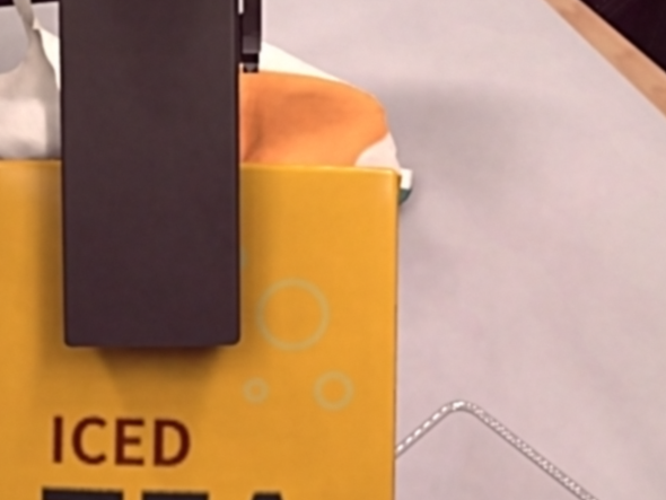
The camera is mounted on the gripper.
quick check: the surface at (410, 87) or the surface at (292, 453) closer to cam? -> surface at (292, 453)
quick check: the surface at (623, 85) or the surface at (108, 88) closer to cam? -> surface at (108, 88)
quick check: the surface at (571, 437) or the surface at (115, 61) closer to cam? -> surface at (115, 61)
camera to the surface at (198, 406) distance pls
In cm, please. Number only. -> 11.2
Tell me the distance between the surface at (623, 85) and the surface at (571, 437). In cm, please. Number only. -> 28.6
